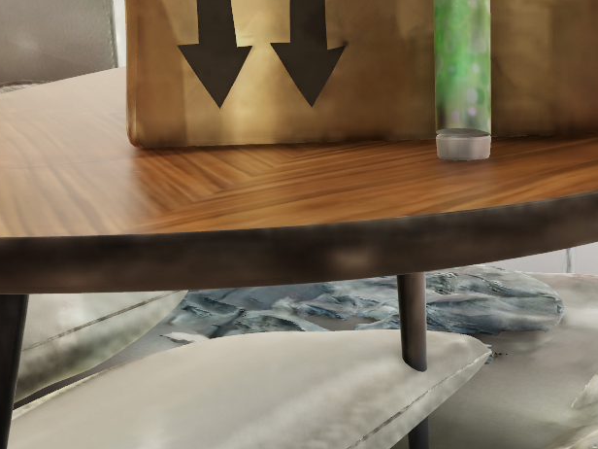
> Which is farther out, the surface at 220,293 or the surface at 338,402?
surface at 220,293
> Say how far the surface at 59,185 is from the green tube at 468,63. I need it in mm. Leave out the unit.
136
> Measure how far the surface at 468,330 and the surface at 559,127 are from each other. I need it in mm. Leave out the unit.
1060
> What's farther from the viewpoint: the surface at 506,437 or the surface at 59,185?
surface at 506,437
